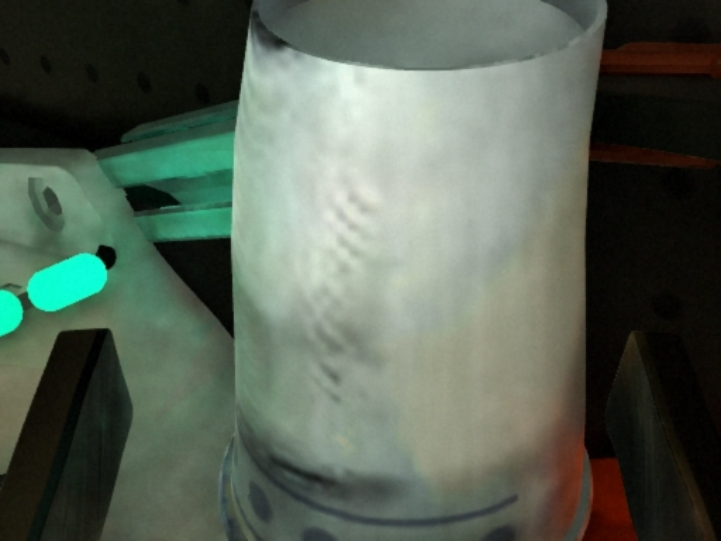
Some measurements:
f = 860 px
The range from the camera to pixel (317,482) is 134 mm.
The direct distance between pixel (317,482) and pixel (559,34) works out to 77 mm.
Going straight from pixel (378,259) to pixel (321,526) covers 51 mm.
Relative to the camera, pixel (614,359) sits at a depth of 176 mm.
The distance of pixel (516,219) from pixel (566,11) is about 38 mm.
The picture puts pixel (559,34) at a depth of 124 mm.
